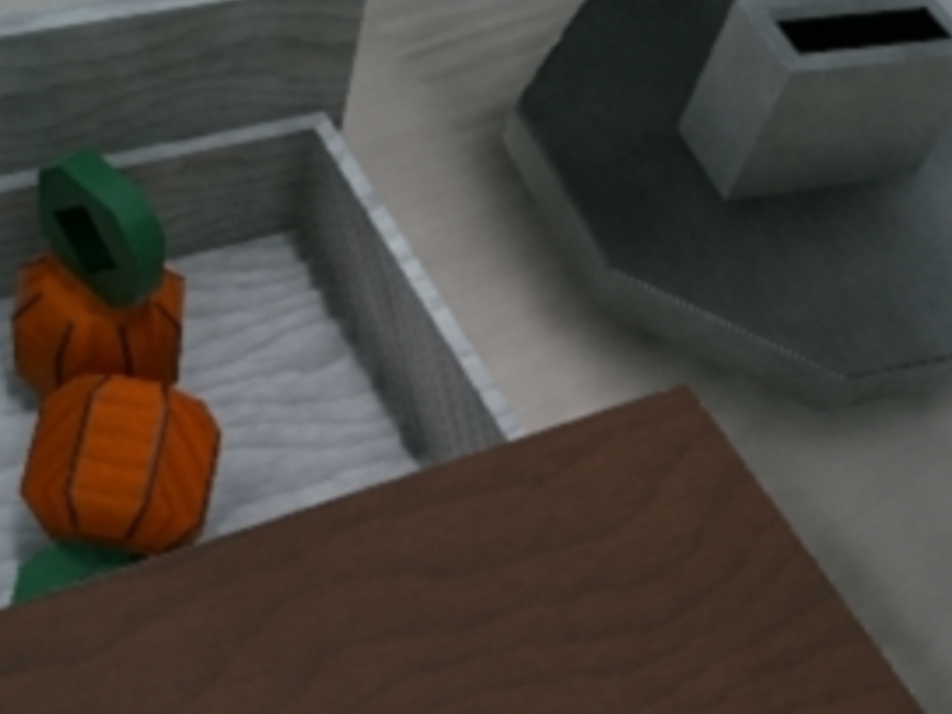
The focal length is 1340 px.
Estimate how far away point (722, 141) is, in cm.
31.9
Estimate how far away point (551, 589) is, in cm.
17.0
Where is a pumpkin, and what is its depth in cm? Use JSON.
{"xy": [71, 288], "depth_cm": 23.7}
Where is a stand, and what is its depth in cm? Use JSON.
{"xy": [680, 180], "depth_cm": 32.4}
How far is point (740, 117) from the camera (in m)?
0.311
